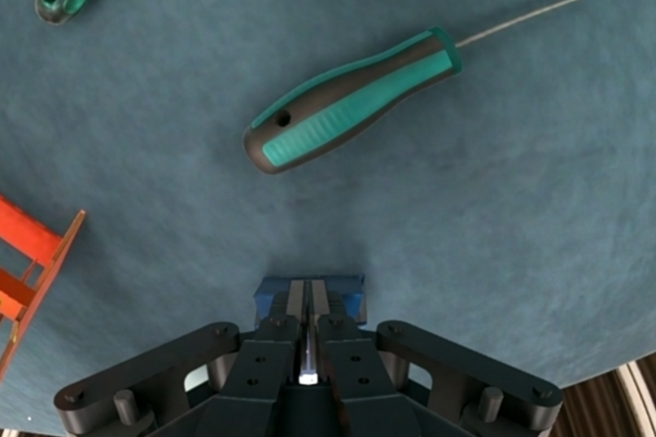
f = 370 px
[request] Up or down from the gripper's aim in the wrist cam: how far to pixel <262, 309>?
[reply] Down by 5 millimeters.
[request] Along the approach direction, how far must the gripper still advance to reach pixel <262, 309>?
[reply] 8 millimeters.
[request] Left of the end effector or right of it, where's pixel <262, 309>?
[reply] Left.
